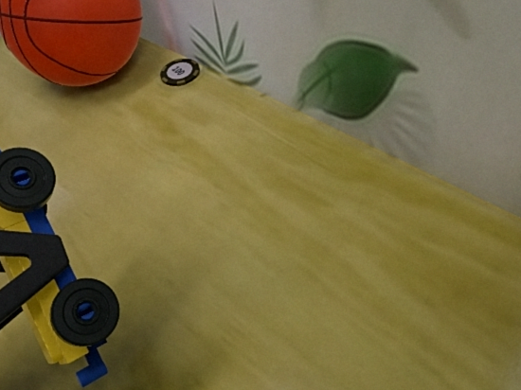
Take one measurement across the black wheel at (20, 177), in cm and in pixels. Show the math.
Real size ≈ 2.8 cm
Opposite edges: (20, 147), (20, 212)
Apparent size = 212 - 147 = 65 px
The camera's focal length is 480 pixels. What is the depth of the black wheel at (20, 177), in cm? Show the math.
Depth = focal length * real size / apparent size = 480 * 2.8 / 65 = 20.7 cm
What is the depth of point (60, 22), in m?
0.39
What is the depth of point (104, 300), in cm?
19.9
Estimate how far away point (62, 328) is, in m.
0.19
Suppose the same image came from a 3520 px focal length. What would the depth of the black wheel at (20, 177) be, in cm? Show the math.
Depth = focal length * real size / apparent size = 3520 * 2.8 / 65 = 151.6 cm
